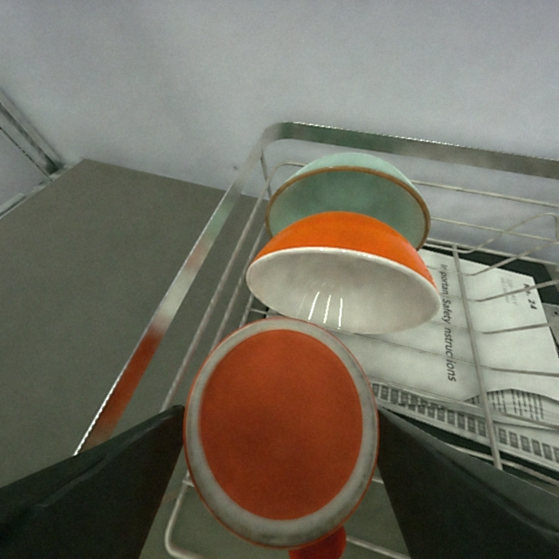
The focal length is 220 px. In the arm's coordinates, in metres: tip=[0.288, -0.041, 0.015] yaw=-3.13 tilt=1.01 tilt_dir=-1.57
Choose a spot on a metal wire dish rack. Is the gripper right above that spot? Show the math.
Metal wire dish rack: at (136, 364)
Going straight down, the gripper lands at: (275, 406)
Gap right in the image: about -0.059 m
Gap up in the image: about 0.014 m
Image right, in the arm's axes = (cos(yaw), sin(yaw)) = (cos(-3.13), sin(-3.13)) = (-1.000, -0.012)
Image up, in the arm's axes = (-sin(yaw), cos(yaw)) = (0.012, -1.000)
Move = gap right * image right + gap up * image up = -0.059 * (-1.000, -0.012) + 0.014 * (0.012, -1.000) = (0.059, -0.013) m
New position = tip + move = (0.288, -0.041) + (0.059, -0.013) = (0.347, -0.054) m
Length of the move = sqrt(0.059^2 + (-0.013)^2) = 0.060 m
Lined up (within 0.02 m)? 0.060 >= 0.02, so no
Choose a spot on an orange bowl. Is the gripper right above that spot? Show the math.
Orange bowl: at (379, 268)
Going straight down, the gripper lands at: (275, 406)
Gap right in the image: about 0.079 m
Gap up in the image: about 0.090 m
Image right, in the arm's axes = (cos(yaw), sin(yaw)) = (cos(-3.13), sin(-3.13)) = (-1.000, -0.012)
Image up, in the arm's axes = (-sin(yaw), cos(yaw)) = (0.012, -1.000)
Move = gap right * image right + gap up * image up = 0.079 * (-1.000, -0.012) + 0.090 * (0.012, -1.000) = (-0.078, -0.091) m
New position = tip + move = (0.288, -0.041) + (-0.078, -0.091) = (0.210, -0.132) m
Length of the move = sqrt((-0.078)^2 + (-0.091)^2) = 0.120 m
Lined up (within 0.02 m)? 0.120 >= 0.02, so no
